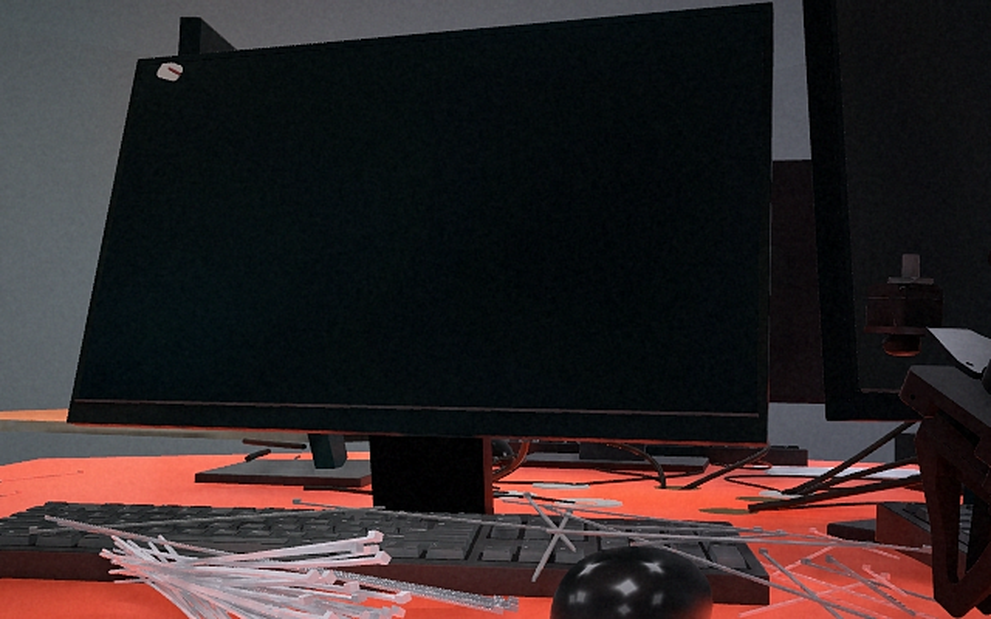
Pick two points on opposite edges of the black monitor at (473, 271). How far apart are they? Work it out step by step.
True size ≈ 46.8 cm
Endpoints: (88, 307), (770, 245)
Apparent size = sqrt((770 - 88)^2 + (307 - 245)^2) = 685 px
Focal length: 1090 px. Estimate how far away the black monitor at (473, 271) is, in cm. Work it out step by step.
Depth = focal length * true size / apparent size = 1090 * 46.8 / 685 = 74.5 cm
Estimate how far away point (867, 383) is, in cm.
57.8
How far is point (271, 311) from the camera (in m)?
0.729
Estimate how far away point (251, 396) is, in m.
0.714
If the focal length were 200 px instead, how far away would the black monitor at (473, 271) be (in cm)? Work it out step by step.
Depth = focal length * true size / apparent size = 200 * 46.8 / 685 = 13.7 cm
